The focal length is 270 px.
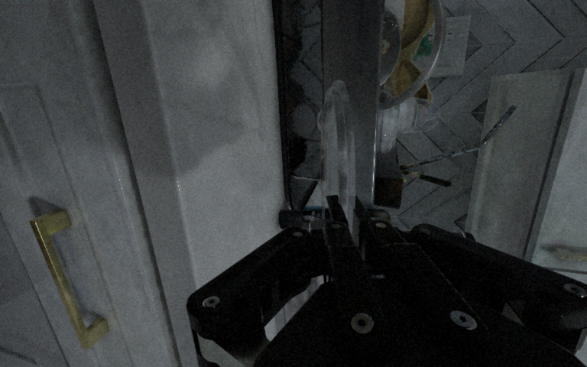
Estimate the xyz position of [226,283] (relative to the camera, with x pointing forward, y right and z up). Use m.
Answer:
(0.090, -0.022, -0.033)

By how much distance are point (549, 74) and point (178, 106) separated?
0.528 meters

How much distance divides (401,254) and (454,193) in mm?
754

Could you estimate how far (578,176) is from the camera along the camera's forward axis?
1.231 ft

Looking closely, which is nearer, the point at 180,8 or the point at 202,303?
the point at 202,303

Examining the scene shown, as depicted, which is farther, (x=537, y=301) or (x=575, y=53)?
(x=575, y=53)

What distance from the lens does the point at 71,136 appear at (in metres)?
0.213

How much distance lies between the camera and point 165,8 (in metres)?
0.171

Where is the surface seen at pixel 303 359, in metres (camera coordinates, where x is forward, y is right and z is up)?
(0.067, 0.002, -0.043)

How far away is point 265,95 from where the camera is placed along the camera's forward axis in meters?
0.322

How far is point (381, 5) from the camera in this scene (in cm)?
27.9

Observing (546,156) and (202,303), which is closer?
(202,303)

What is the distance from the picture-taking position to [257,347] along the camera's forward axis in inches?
3.02

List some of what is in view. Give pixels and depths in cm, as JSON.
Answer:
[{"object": "black utensil", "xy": [437, 182], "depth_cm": 37.8}]

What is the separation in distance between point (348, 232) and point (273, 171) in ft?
0.815

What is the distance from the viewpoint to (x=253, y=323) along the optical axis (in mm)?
78

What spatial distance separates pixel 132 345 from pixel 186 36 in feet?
1.022

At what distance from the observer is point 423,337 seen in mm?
72
